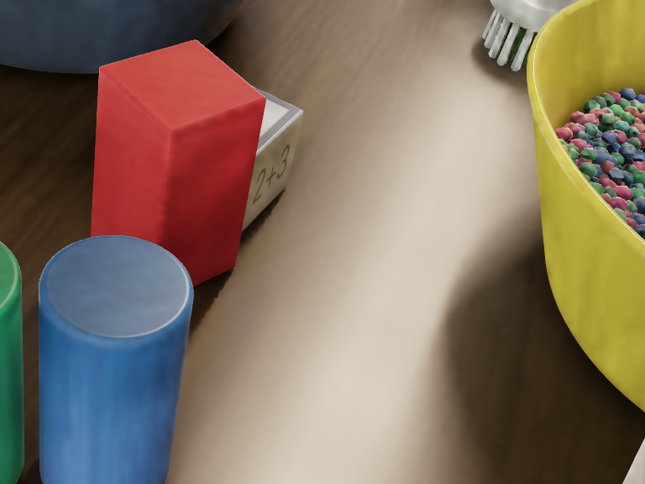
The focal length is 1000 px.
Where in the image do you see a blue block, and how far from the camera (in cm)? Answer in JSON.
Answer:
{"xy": [87, 404], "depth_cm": 19.1}

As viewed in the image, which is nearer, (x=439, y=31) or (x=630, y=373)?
(x=630, y=373)

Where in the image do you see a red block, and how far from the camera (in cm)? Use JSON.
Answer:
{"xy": [198, 136], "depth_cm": 23.5}

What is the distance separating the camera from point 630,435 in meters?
0.266

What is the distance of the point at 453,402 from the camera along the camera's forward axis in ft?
0.861

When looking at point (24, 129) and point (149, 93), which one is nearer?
point (149, 93)

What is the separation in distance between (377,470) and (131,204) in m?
0.090

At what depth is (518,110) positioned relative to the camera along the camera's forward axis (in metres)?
0.372

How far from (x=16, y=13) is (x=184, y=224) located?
0.333 ft

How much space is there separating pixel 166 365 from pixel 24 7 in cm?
15.8

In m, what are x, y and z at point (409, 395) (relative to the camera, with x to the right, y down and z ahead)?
(0.023, 0.040, 0.261)

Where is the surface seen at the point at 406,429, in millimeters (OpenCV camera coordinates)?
(21, 48, 253)

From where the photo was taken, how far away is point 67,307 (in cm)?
18.2

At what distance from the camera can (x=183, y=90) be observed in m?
0.239

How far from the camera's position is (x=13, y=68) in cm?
33.0

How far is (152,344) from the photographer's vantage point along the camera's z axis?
0.182 m

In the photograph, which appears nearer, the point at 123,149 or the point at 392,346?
the point at 123,149

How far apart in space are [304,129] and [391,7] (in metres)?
0.100

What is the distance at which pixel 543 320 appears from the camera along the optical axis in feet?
0.958
